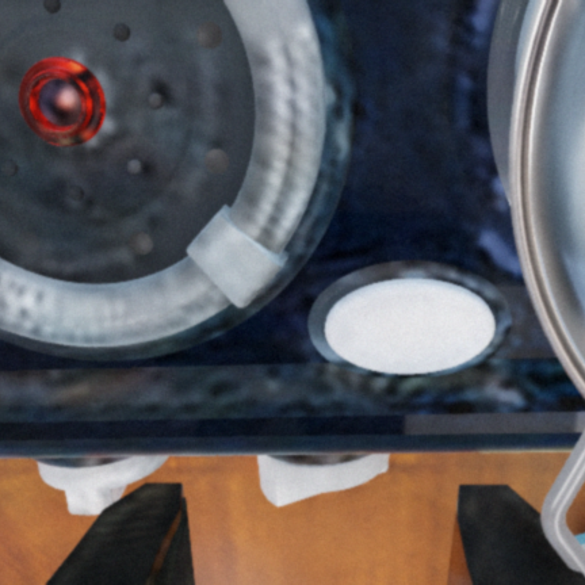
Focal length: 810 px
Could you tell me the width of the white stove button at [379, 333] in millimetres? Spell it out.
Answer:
seventeen millimetres
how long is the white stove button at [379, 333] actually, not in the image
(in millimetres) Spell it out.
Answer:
twenty-nine millimetres
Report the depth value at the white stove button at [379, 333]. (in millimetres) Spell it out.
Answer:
one hundred thirty-eight millimetres
